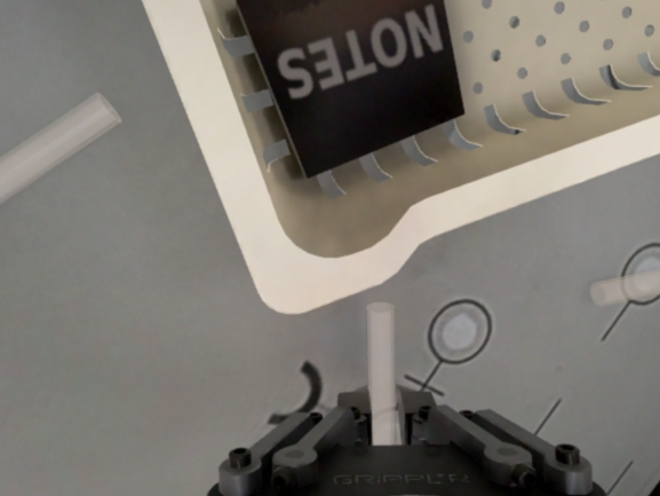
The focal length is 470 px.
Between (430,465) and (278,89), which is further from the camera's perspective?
(278,89)

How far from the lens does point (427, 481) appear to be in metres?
0.113

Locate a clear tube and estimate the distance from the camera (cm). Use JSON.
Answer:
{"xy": [42, 160], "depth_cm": 17.8}

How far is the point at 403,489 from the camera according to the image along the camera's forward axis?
110mm

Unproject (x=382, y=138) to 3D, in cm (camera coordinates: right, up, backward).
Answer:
(2.2, 4.6, -19.7)

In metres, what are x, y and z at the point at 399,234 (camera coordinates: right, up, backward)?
(0.022, 0.004, -0.150)

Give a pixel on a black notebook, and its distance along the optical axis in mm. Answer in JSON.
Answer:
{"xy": [388, 47], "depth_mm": 188}

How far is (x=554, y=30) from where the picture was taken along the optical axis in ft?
0.700

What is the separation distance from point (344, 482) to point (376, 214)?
0.084 meters

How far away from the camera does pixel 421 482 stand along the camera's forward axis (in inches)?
4.43

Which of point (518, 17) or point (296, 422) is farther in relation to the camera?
point (518, 17)

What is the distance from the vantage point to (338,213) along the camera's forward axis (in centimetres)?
17.3

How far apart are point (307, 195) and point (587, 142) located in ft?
0.353

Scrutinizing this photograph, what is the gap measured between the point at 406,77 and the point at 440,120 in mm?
23

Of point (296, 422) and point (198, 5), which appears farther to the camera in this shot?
point (296, 422)

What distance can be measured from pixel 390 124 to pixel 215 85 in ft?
0.310

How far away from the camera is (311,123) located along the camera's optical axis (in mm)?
190

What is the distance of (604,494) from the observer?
104 millimetres

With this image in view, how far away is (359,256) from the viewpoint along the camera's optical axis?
139mm
